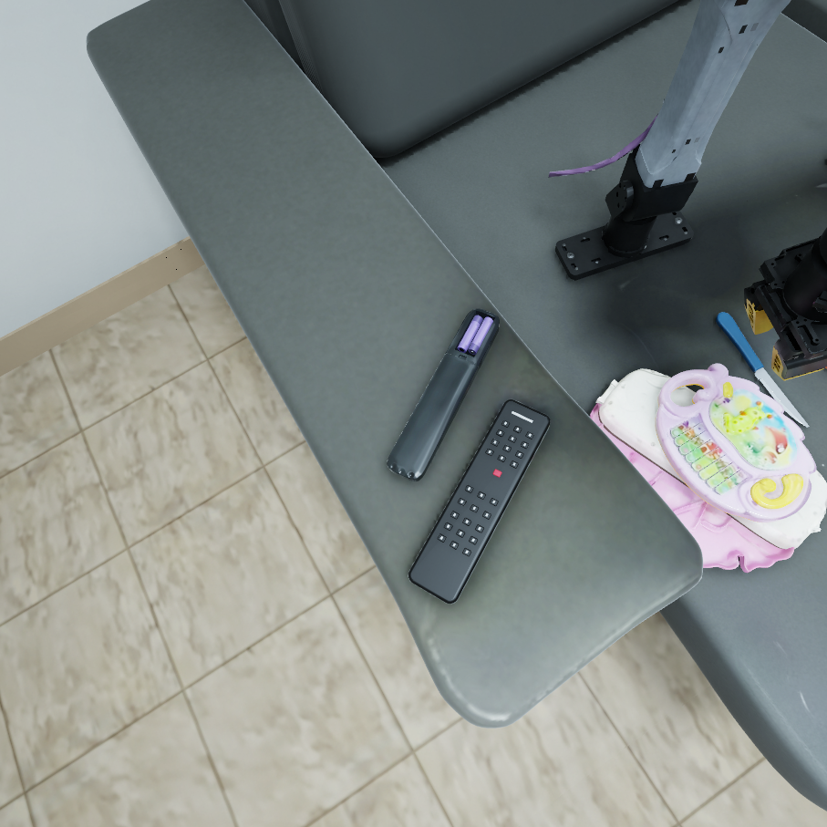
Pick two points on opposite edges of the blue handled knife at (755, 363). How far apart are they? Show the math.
True span ≈ 18.2 cm
Edge pixels: (719, 313), (798, 422)
Span in pixels = √((798 − 719)² + (422 − 313)²) = 135 px
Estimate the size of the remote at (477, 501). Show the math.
True span ≈ 19.9 cm
Edge pixels: (429, 593), (528, 406)
Span in pixels = √((528 − 429)² + (593 − 406)²) = 212 px
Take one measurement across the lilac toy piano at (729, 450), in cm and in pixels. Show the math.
True span ≈ 14.9 cm
Edge pixels: (695, 493), (772, 397)
Span in pixels = √((772 − 695)² + (493 − 397)²) = 123 px
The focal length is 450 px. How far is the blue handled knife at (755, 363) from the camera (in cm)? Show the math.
Distance from the camera = focal length × true span ÷ span in pixels = 450 × 18.2 ÷ 135 = 60.7 cm
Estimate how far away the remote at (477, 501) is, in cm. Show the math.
Distance from the camera = focal length × true span ÷ span in pixels = 450 × 19.9 ÷ 212 = 42.2 cm
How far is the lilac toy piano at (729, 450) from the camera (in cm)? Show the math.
Distance from the camera = focal length × true span ÷ span in pixels = 450 × 14.9 ÷ 123 = 54.5 cm
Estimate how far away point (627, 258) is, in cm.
68.3
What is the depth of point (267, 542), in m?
1.041
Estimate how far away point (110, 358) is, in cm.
122.0
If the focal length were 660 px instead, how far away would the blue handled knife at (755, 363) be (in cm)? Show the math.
Distance from the camera = focal length × true span ÷ span in pixels = 660 × 18.2 ÷ 135 = 89.0 cm
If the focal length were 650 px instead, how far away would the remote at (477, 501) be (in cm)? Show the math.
Distance from the camera = focal length × true span ÷ span in pixels = 650 × 19.9 ÷ 212 = 61.0 cm
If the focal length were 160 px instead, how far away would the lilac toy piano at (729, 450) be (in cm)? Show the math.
Distance from the camera = focal length × true span ÷ span in pixels = 160 × 14.9 ÷ 123 = 19.4 cm
